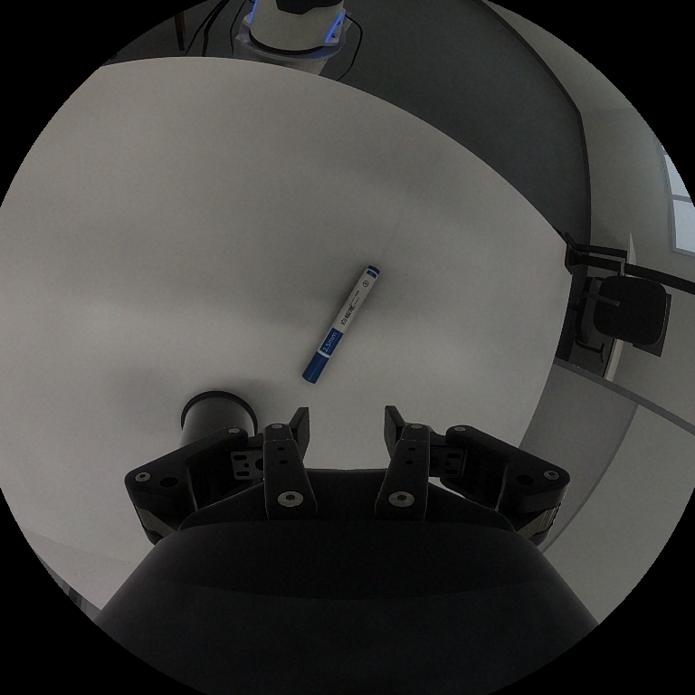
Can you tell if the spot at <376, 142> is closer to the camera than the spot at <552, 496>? nope
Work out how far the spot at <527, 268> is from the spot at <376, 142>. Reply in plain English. Around 36.3cm.
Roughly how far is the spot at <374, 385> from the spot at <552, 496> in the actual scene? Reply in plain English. I'd say 28.0cm.
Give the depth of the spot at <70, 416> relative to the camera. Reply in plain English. Somewhere near 17.5cm.
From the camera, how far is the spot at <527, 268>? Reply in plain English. Roughly 39.7cm.
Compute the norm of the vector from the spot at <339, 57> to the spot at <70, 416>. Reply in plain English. 160.4cm
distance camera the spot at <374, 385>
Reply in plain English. Roughly 32.7cm from the viewpoint.
